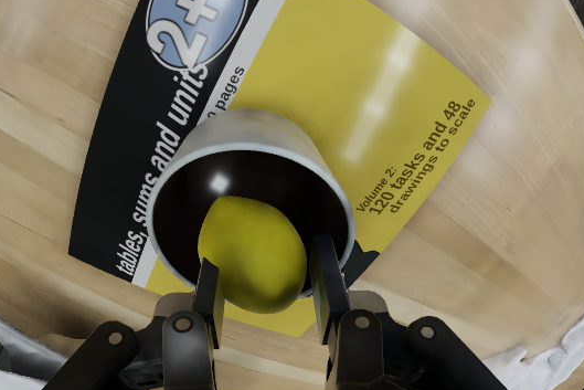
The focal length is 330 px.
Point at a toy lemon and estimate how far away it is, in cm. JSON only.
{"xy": [248, 249], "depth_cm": 10.1}
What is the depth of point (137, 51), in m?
0.146
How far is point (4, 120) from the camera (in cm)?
16.7
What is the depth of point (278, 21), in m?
0.141
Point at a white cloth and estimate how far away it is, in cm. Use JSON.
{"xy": [534, 376], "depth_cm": 35.8}
